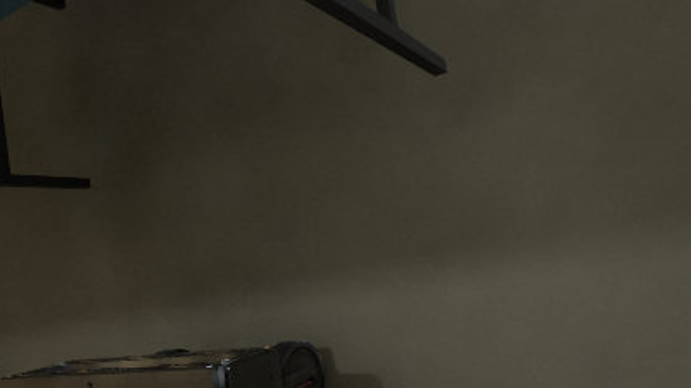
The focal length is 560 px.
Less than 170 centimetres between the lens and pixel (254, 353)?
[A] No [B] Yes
[B]
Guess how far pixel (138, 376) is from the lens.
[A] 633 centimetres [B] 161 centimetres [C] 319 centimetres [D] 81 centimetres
[D]
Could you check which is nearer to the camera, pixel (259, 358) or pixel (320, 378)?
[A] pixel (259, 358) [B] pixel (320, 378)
[A]
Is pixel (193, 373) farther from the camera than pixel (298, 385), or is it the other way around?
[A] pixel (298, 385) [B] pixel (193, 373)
[A]
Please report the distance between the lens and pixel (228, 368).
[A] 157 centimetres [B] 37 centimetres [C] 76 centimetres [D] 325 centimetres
[C]
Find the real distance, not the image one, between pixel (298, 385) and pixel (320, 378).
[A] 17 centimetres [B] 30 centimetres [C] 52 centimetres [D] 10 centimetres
[D]
